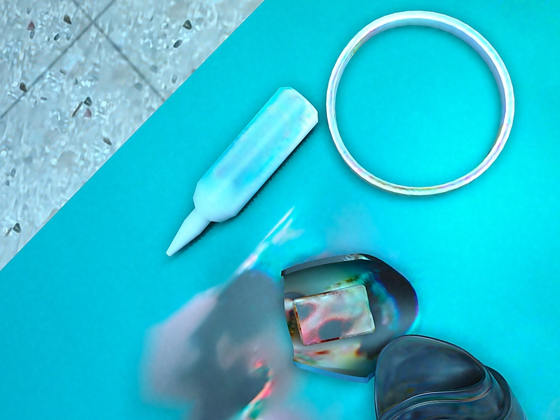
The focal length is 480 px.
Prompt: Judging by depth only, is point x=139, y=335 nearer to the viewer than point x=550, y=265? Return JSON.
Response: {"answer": false}

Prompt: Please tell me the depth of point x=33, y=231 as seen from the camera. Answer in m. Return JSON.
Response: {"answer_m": 1.087}

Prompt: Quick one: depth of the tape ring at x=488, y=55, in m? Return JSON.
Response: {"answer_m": 0.216}

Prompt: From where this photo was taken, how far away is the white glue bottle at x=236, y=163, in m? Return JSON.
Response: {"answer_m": 0.217}

